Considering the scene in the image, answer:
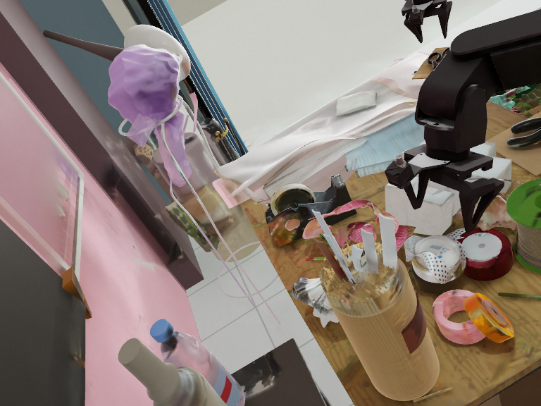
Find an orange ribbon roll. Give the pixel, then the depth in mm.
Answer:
(486, 313), 603 mm

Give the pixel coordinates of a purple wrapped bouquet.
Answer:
[132, 70]

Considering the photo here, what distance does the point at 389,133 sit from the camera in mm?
1047

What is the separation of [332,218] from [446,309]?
1.019 feet

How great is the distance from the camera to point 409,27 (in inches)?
43.87

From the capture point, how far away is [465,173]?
0.583 m

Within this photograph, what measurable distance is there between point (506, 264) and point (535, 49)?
0.317m

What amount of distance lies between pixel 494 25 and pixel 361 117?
56.0cm

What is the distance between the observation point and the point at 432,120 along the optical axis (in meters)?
0.614

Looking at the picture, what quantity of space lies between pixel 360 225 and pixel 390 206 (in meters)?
0.078

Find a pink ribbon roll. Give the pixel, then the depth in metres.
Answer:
[445,307], 0.668 metres

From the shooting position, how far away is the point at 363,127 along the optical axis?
1.112m

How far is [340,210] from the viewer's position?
827 mm

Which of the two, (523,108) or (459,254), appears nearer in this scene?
(459,254)

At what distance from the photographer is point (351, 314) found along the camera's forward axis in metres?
0.509

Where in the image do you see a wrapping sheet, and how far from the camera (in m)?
(282, 149), 1.110 m

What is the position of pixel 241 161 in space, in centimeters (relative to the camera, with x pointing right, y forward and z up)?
(-7.5, 120.5, 10.8)

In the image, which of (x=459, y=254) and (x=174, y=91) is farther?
(x=174, y=91)

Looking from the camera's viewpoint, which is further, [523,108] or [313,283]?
[523,108]

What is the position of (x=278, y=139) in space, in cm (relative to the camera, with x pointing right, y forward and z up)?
(2.2, 123.6, 17.2)

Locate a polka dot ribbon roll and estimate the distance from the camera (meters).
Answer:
[432,267], 0.671 meters

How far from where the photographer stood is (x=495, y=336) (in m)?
0.594
